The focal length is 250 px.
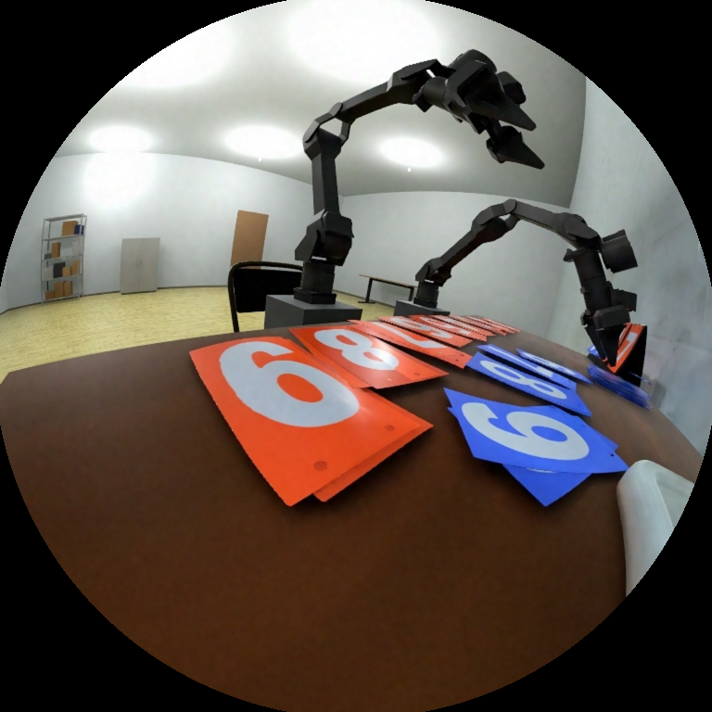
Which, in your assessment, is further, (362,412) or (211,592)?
(362,412)

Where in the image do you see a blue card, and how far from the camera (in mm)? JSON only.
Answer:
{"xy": [535, 438], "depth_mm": 119}

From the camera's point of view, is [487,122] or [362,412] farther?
[487,122]

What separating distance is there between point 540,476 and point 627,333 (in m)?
0.70

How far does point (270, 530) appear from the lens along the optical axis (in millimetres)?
59

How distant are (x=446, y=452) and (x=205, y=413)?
11.9 cm

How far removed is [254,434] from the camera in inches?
3.70

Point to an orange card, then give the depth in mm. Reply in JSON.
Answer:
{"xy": [284, 385], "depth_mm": 133}

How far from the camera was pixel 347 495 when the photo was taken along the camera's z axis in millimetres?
79

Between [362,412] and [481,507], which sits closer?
[481,507]

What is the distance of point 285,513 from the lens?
0.07 m

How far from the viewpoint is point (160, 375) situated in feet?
0.40

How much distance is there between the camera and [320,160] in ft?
1.28

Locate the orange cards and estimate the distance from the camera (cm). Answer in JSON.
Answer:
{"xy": [333, 338], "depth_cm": 24.5}

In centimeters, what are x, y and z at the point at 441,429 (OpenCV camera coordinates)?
(4.8, 4.1, 12.9)

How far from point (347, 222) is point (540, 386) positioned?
0.41m

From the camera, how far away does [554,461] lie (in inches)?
3.82

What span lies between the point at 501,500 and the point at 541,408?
0.13m

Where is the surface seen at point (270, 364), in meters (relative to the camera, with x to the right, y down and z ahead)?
(-0.054, 0.006, 0.152)

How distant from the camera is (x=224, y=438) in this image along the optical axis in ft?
0.30
